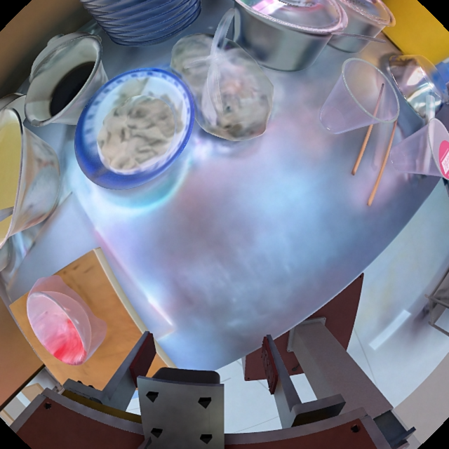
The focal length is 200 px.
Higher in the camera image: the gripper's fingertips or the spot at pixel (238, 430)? the gripper's fingertips
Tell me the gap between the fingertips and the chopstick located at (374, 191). 13.3 in
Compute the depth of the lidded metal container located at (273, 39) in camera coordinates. 7.5 in
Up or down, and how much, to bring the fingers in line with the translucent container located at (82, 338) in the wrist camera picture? 2.7 in down
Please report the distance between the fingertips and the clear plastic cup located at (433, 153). 14.5 in
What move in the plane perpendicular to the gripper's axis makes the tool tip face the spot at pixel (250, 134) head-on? 1.8 in to the right / 7.8 in up
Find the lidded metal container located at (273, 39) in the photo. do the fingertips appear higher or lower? lower
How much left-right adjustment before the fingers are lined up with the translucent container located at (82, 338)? 7.2 in to the left
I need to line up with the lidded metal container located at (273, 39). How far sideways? 3.1 in to the right
